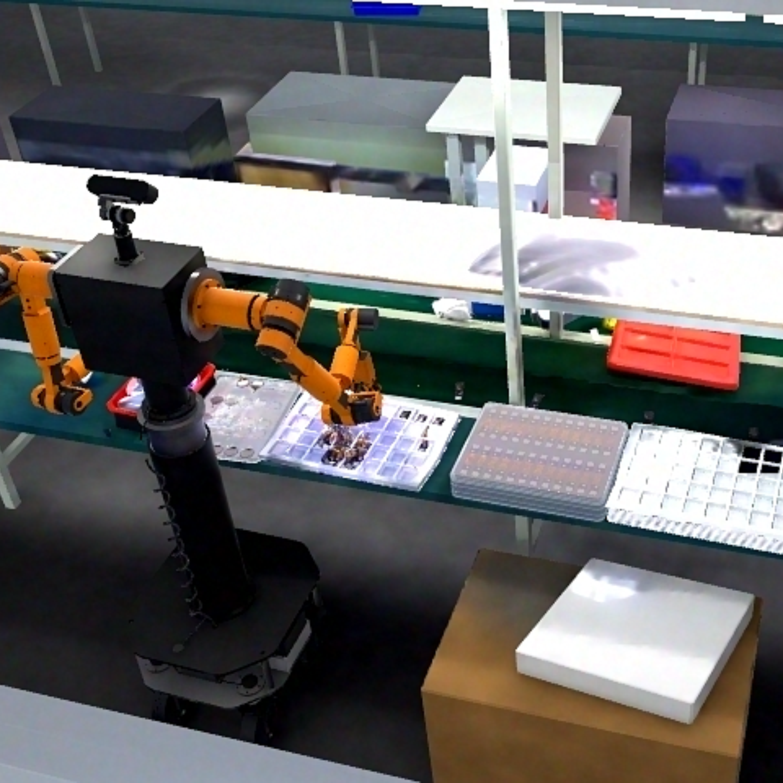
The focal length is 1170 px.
Prompt: I'm curious how wide the white square slab at 614,633 is.
Response: It measures about 1.5 ft.

Prompt: Give me the depth of the translucent tray at 491,442.
Response: It's 10.2 ft away.

Prompt: Tell me the distance from the camera to the white square slab at 614,633.
Response: I'd estimate 9.3 ft.

Prompt: Depth of the white divided tray at 389,441 from the viewer?
Response: The camera is 10.7 ft from the white divided tray at 389,441.

